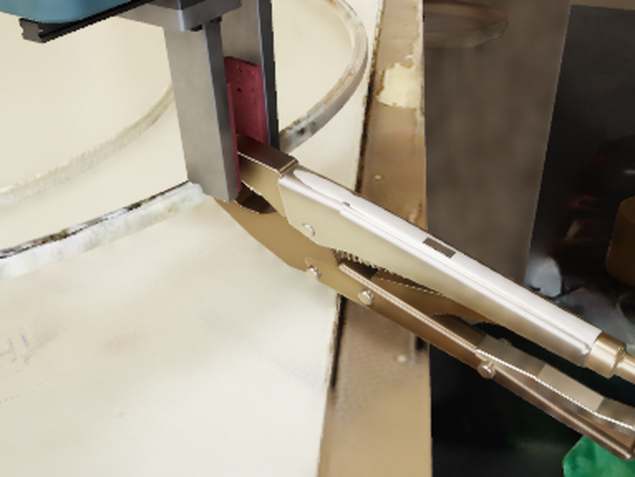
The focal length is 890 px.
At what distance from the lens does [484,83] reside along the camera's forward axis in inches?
38.66

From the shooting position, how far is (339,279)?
0.994 ft

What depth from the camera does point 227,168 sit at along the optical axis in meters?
0.292

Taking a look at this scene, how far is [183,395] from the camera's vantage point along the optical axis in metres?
0.282

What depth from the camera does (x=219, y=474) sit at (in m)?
0.256

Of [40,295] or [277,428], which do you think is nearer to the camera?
[277,428]

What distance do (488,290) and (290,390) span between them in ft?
0.231

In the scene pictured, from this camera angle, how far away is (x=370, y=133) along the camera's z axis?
43.9 centimetres

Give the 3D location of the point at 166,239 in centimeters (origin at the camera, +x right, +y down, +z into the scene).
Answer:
(-5.8, 0.0, 35.0)

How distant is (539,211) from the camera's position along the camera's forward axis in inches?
56.38

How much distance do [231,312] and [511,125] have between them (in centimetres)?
77.5

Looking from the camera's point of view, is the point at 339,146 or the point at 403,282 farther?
the point at 339,146

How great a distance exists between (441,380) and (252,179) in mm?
853

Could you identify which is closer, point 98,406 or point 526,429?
point 98,406

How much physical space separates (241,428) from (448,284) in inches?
2.95

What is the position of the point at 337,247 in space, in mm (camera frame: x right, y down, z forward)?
(7, 3, 291)

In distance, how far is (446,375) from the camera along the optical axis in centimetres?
111.9
